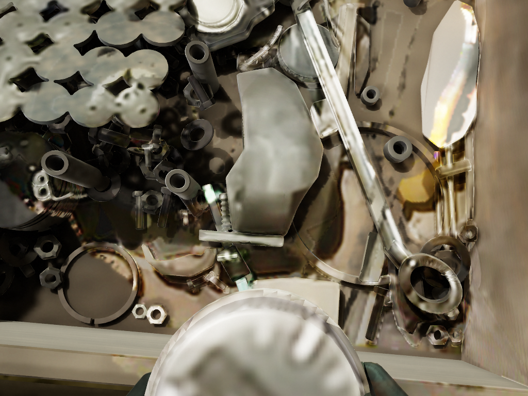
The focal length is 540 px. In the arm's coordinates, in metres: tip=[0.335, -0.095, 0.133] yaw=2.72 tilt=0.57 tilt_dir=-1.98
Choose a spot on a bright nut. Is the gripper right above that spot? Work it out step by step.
Bright nut: at (149, 312)
Going straight down, the gripper lands at: (263, 299)
Gap right in the image ≈ -0.062 m
Gap up in the image ≈ -0.005 m
Image right, in the arm's axes = (cos(yaw), sin(yaw)) = (cos(2.72), sin(2.72)) = (-0.912, 0.409)
Image up, in the arm's axes = (-sin(yaw), cos(yaw)) = (-0.409, -0.912)
Move = gap right × image right + gap up × image up = -0.062 × (-0.912, 0.409) + (-0.005) × (-0.409, -0.912) = (0.059, -0.021) m
Goal = tip + move = (0.335, -0.095) + (0.059, -0.021) = (0.394, -0.116) m
Distance to move = √(0.059² + (-0.021)²) = 0.063 m
Lined up (within 0.02 m)? 0.063 ≥ 0.02, so no
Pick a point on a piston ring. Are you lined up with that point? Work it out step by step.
Piston ring: at (64, 268)
Going straight down, the gripper lands at: (263, 299)
Gap right in the image ≈ -0.108 m
Gap up in the image ≈ 0.022 m
Image right, in the arm's axes = (cos(yaw), sin(yaw)) = (cos(2.72), sin(2.72)) = (-0.912, 0.409)
Image up, in the arm's axes = (-sin(yaw), cos(yaw)) = (-0.409, -0.912)
Move = gap right × image right + gap up × image up = -0.108 × (-0.912, 0.409) + 0.022 × (-0.409, -0.912) = (0.089, -0.064) m
Goal = tip + move = (0.335, -0.095) + (0.089, -0.064) = (0.424, -0.159) m
Distance to move = √(0.089² + (-0.064)²) = 0.110 m
Lined up (within 0.02 m)? 0.110 ≥ 0.02, so no
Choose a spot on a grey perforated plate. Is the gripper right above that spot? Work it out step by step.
Grey perforated plate: at (71, 17)
Going straight down, the gripper lands at: (263, 299)
Gap right in the image ≈ -0.088 m
Gap up in the image ≈ 0.148 m
Image right, in the arm's axes = (cos(yaw), sin(yaw)) = (cos(2.72), sin(2.72)) = (-0.912, 0.409)
Image up, in the arm's axes = (-sin(yaw), cos(yaw)) = (-0.409, -0.912)
Move = gap right × image right + gap up × image up = -0.088 × (-0.912, 0.409) + 0.148 × (-0.409, -0.912) = (0.020, -0.171) m
Goal = tip + move = (0.335, -0.095) + (0.020, -0.171) = (0.355, -0.266) m
Distance to move = √(0.020² + (-0.171)²) = 0.172 m
Lined up (within 0.02 m)? 0.172 ≥ 0.02, so no
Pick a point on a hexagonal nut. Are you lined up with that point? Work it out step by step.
Hexagonal nut: at (445, 333)
Going straight down, the gripper lands at: (263, 299)
Gap right in the image ≈ 0.097 m
Gap up in the image ≈ -0.023 m
Image right, in the arm's axes = (cos(yaw), sin(yaw)) = (cos(2.72), sin(2.72)) = (-0.912, 0.409)
Image up, in the arm's axes = (-sin(yaw), cos(yaw)) = (-0.409, -0.912)
Move = gap right × image right + gap up × image up = 0.097 × (-0.912, 0.409) + (-0.023) × (-0.409, -0.912) = (-0.079, 0.061) m
Goal = tip + move = (0.335, -0.095) + (-0.079, 0.061) = (0.256, -0.034) m
Distance to move = √((-0.079)² + 0.061²) = 0.100 m
Lined up (within 0.02 m)? 0.100 ≥ 0.02, so no
